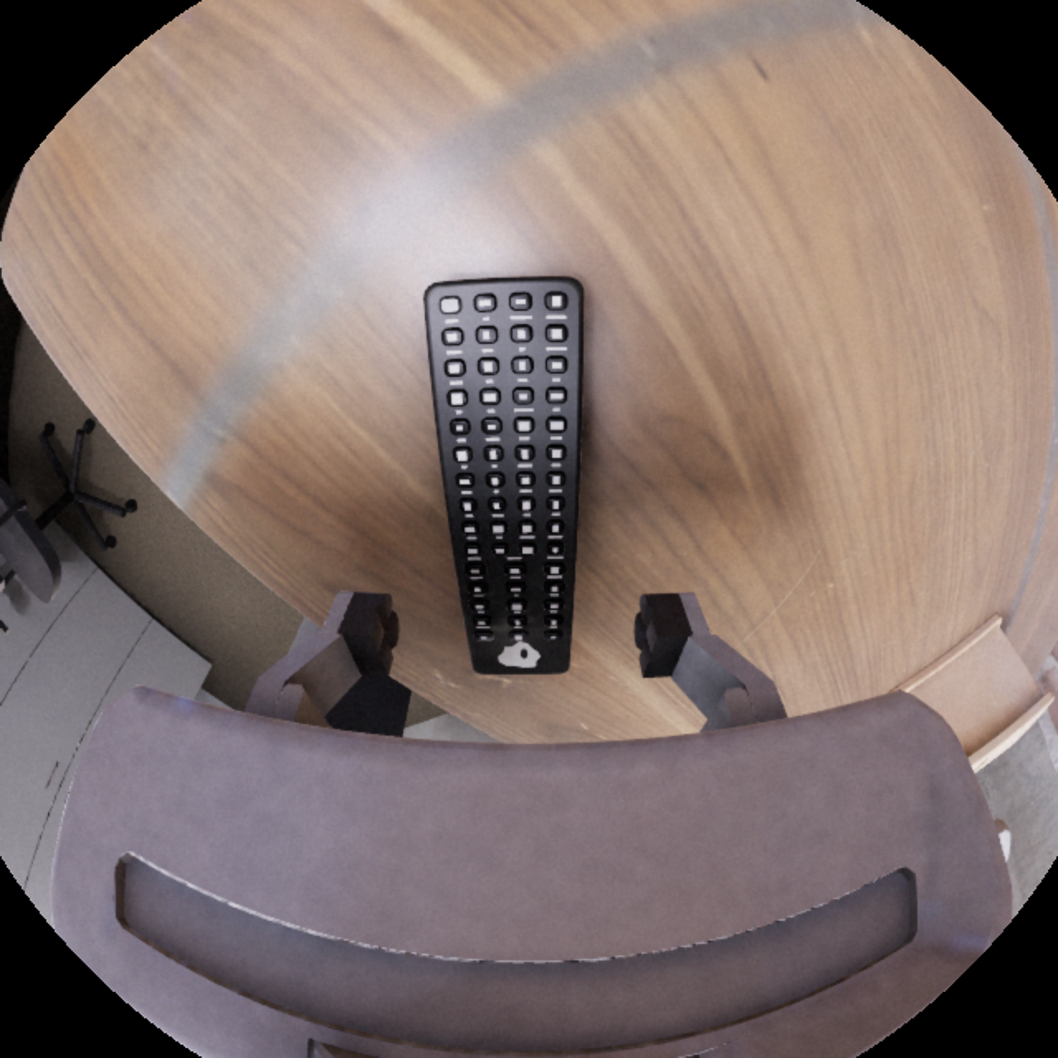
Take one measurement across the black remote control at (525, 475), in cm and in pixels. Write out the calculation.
Real span ≈ 4.5 cm
Endpoints: (441, 475), (580, 475)
Span in the image = 580 − 441 = 139 px
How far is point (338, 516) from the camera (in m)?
0.168
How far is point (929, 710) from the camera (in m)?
0.060
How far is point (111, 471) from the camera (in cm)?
109.2
